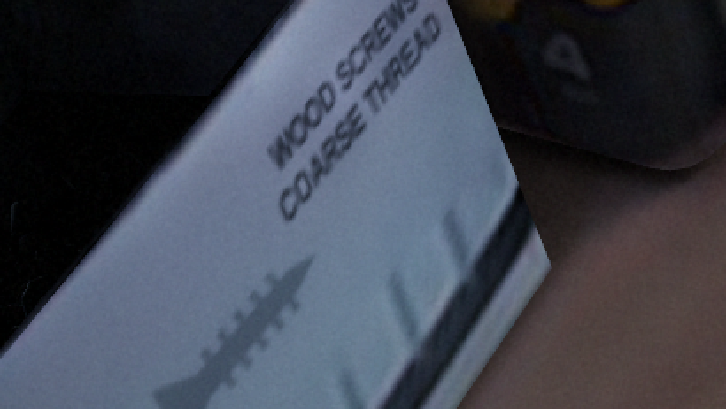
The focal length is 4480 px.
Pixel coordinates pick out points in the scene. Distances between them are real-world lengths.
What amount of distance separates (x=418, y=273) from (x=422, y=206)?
0.034 feet

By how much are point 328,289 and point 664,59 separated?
0.079 m

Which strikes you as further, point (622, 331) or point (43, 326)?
point (622, 331)

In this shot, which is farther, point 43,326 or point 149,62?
point 149,62

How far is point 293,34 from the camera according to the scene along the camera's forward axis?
0.660m

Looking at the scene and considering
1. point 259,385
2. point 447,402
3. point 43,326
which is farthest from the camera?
point 447,402

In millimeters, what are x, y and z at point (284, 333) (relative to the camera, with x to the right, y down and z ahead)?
(-12, 19, 660)

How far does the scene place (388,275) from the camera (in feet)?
2.240

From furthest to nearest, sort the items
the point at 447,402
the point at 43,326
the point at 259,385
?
the point at 447,402
the point at 259,385
the point at 43,326

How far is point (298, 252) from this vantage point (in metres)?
0.663

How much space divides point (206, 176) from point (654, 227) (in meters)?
0.105

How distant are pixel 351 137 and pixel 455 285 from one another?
0.124 ft

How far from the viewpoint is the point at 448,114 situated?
69.5 centimetres

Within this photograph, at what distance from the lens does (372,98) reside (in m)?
0.677

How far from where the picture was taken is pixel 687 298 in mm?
704

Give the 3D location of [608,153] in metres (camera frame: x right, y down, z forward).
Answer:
(0.040, -0.008, 0.738)

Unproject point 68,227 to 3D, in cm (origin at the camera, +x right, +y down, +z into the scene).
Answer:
(-4.7, 0.4, 71.0)

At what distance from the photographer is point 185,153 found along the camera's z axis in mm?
639

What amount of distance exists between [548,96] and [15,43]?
0.294 feet

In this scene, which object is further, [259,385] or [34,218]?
[34,218]

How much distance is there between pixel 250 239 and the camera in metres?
0.653

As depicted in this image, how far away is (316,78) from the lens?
26.18 inches

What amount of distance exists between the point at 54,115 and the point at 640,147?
0.097 m
